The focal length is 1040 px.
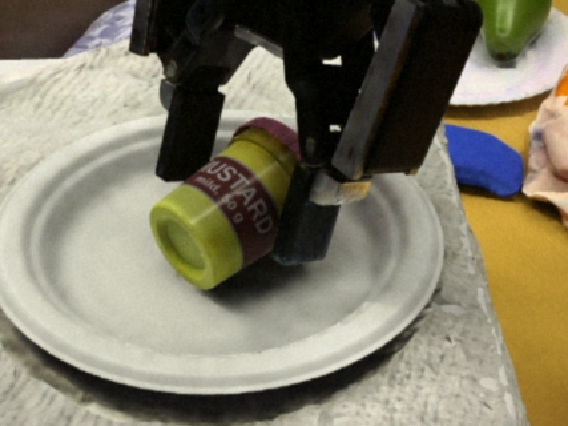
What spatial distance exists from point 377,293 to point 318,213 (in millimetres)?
37

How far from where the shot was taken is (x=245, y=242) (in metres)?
0.378

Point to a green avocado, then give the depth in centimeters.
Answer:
(506, 35), 85.0 centimeters

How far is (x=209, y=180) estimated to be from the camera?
14.97 inches

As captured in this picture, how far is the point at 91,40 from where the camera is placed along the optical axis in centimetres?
70.8

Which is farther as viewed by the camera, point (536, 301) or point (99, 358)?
point (536, 301)

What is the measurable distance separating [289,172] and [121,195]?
0.295ft

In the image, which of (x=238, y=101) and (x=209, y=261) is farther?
(x=238, y=101)

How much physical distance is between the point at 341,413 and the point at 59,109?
213 mm

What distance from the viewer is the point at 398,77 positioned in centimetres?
31.9

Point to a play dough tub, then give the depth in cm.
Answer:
(225, 238), 37.2 cm

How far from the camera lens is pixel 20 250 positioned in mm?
384

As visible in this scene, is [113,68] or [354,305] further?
[113,68]

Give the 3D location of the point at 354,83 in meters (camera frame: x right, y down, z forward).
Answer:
(0.024, -0.044, 0.356)

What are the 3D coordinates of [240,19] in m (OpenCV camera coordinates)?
(-0.016, -0.069, 0.372)

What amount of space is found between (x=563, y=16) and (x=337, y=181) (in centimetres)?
62.5

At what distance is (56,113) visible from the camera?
1.558ft

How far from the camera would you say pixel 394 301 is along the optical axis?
1.199ft

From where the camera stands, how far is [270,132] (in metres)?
0.389
